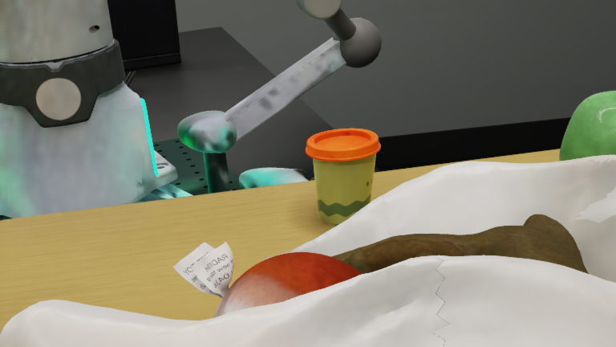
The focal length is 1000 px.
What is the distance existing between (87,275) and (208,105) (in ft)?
2.586

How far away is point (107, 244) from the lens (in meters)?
0.685

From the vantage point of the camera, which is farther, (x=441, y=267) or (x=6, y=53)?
(x=6, y=53)

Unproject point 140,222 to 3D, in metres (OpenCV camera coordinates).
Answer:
(-0.120, 0.035, 0.718)

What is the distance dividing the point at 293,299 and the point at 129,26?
144.6 centimetres

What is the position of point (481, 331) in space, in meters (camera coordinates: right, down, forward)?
(0.042, 0.038, 0.241)

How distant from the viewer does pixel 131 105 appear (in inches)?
36.20

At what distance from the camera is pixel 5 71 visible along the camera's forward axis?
0.862 m

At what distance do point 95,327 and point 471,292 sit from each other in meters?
0.090

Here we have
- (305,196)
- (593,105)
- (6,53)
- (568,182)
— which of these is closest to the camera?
(568,182)

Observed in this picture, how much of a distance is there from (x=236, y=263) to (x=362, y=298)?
40.2 cm

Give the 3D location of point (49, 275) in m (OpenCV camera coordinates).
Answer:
(-0.166, 0.066, 0.644)

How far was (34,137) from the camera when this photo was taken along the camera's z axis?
877 millimetres

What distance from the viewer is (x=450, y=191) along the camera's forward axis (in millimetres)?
516

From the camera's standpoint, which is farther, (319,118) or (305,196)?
(319,118)

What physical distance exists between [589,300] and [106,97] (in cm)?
70.1

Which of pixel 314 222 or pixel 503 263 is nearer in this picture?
pixel 503 263

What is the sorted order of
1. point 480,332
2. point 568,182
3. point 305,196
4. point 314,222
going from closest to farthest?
point 480,332 < point 568,182 < point 314,222 < point 305,196

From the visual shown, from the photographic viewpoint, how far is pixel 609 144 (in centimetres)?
62.7

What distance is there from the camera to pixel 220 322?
0.752 feet

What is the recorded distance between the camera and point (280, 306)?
0.767 ft

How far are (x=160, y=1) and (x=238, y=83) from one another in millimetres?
221

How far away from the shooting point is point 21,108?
0.873m
